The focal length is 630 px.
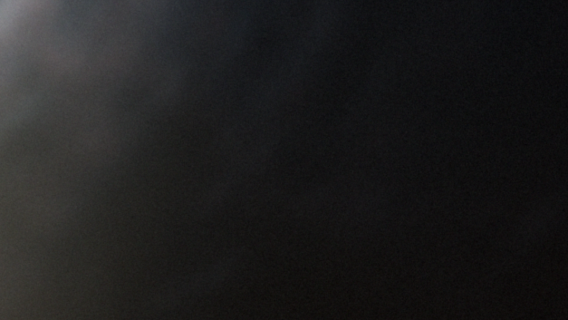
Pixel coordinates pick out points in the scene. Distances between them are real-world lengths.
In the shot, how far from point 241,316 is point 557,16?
2.155 ft

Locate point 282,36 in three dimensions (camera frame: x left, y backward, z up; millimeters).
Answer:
(3, -1063, 207)

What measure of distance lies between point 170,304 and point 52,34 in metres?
0.887

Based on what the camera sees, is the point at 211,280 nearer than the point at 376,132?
No

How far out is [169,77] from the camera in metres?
1.280

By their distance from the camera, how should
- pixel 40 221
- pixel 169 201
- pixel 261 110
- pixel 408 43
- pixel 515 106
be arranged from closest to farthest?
pixel 515 106
pixel 408 43
pixel 261 110
pixel 169 201
pixel 40 221

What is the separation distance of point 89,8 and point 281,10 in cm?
69.2

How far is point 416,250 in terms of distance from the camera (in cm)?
83.9

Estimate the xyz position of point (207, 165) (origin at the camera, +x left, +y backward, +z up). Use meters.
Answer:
(0.140, -1.162, -0.010)

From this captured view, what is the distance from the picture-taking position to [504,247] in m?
0.757

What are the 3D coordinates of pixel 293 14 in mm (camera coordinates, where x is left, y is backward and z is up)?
(-16, -1050, 240)

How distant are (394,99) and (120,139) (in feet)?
2.343

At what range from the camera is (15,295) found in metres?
1.666

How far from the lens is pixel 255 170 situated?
1071 millimetres

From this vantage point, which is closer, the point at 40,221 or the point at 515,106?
the point at 515,106

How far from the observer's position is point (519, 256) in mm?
743

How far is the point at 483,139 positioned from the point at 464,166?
0.041m

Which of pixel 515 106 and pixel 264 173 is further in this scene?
pixel 264 173

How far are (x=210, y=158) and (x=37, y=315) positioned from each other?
74.3cm

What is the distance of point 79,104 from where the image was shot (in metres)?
1.537

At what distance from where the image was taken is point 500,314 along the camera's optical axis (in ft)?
2.462

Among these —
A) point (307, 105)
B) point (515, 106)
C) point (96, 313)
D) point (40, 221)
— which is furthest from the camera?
point (40, 221)

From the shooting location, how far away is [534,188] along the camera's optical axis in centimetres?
74.0
